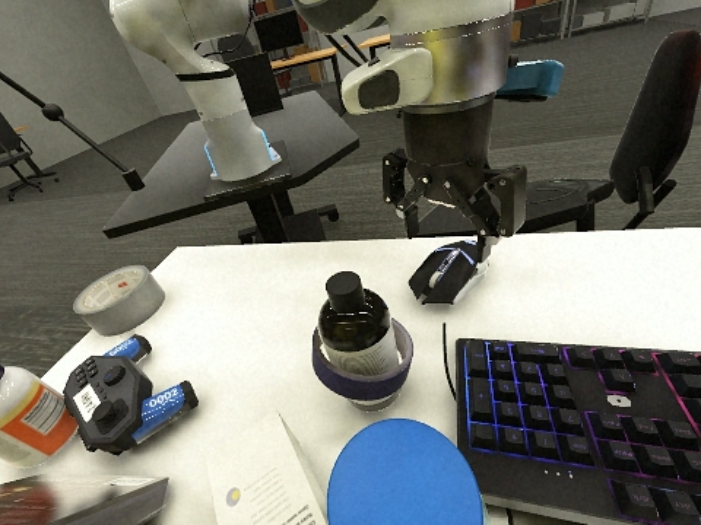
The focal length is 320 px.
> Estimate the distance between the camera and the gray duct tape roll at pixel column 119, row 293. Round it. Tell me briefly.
About 50 cm.
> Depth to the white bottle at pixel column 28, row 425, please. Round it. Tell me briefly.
It's 29 cm away.
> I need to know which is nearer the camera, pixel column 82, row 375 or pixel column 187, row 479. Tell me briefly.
Looks like pixel column 187, row 479.
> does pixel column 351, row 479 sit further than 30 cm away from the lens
no
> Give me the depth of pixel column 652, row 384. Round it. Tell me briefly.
Roughly 24 cm.
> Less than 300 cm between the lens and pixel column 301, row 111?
yes
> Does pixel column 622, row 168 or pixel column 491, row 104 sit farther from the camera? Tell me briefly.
Pixel column 622, row 168 is further.
